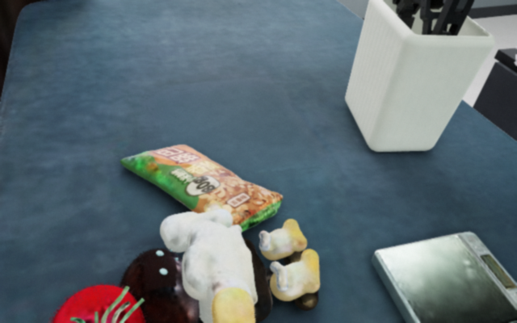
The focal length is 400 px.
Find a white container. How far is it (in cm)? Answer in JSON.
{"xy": [401, 92], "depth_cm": 48.3}
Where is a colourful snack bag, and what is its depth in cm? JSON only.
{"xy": [171, 165], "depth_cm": 48.1}
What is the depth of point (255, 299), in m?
0.327
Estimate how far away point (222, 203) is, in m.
0.432
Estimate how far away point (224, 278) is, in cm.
30.7
